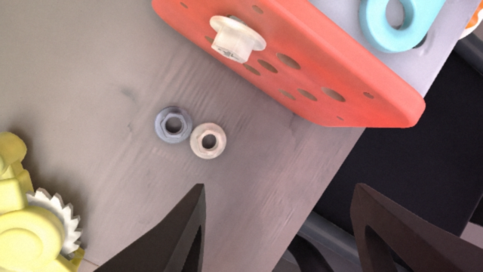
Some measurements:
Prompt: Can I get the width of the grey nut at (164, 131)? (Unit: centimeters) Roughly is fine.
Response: about 3 centimeters

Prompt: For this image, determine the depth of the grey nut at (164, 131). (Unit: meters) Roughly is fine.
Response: about 0.28 meters

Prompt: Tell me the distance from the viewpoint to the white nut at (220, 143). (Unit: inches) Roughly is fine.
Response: about 11 inches

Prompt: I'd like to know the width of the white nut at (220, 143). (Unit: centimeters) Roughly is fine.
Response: about 3 centimeters

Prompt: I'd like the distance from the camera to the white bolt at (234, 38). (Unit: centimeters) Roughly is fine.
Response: about 17 centimeters

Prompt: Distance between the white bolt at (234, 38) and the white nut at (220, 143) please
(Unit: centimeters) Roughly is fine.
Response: about 13 centimeters

